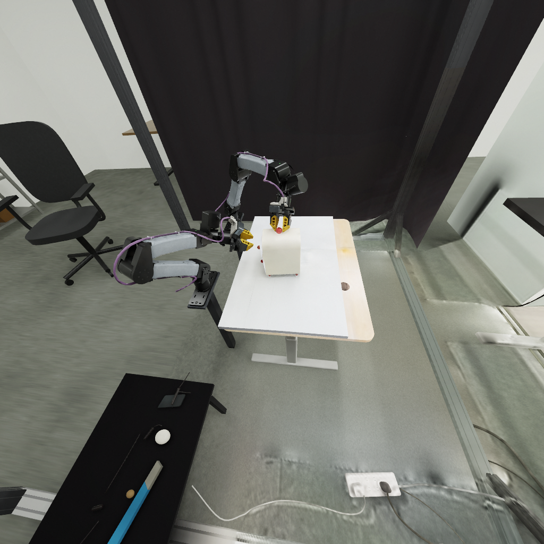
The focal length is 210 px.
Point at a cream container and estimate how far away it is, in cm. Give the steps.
Location: (283, 252)
Endpoints: (260, 251), (300, 251)
Size in pixels = 300 - 260 = 40 px
Physical size ~ 16.6 cm
Depth = focal length * physical size / size in pixels = 210 * 16.6 / 40 = 87.2 cm
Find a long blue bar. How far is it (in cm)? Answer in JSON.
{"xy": [126, 519], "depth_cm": 64.8}
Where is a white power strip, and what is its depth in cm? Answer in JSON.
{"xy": [365, 479], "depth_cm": 90.2}
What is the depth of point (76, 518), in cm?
67.0
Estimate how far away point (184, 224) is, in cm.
213.7
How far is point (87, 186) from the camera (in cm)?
167.6
